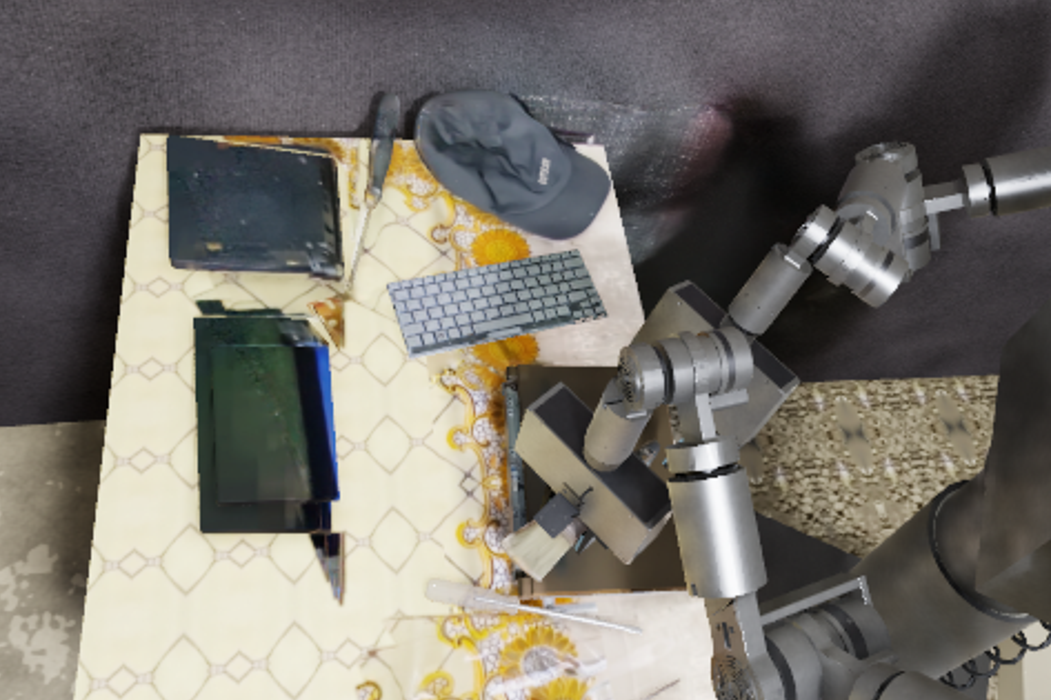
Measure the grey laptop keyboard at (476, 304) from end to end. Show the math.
Actual size ≈ 25.4 cm
Edges: (397, 319), (592, 284)
Apparent size = √((592 - 397)² + (319 - 284)²) = 198 px
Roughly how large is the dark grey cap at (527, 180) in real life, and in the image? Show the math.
Actual size ≈ 29.2 cm
Edges: (420, 106), (589, 224)
Apparent size = √((589 - 420)² + (224 - 106)²) = 206 px
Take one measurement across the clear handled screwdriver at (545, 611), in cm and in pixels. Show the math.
Actual size ≈ 22.5 cm
Edges: (426, 588), (642, 631)
Apparent size = √((642 - 426)² + (631 - 588)²) = 220 px
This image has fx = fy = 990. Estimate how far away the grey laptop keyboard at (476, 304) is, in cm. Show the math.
Distance = focal length · actual size / apparent size = 990 · 25.4 / 198 = 127.0 cm
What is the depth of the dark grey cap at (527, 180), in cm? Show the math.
Distance = focal length · actual size / apparent size = 990 · 29.2 / 206 = 140.3 cm
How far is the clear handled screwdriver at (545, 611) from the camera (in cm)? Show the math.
Distance = focal length · actual size / apparent size = 990 · 22.5 / 220 = 101.2 cm
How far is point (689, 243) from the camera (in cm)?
178.2
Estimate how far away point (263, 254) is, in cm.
118.5
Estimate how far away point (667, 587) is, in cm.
103.4
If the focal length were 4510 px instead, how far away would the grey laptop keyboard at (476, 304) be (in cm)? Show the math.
Distance = focal length · actual size / apparent size = 4510 · 25.4 / 198 = 578.6 cm
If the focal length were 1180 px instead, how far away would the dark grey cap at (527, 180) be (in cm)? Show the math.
Distance = focal length · actual size / apparent size = 1180 · 29.2 / 206 = 167.3 cm
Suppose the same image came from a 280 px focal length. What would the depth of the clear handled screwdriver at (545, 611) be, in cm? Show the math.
Distance = focal length · actual size / apparent size = 280 · 22.5 / 220 = 28.6 cm
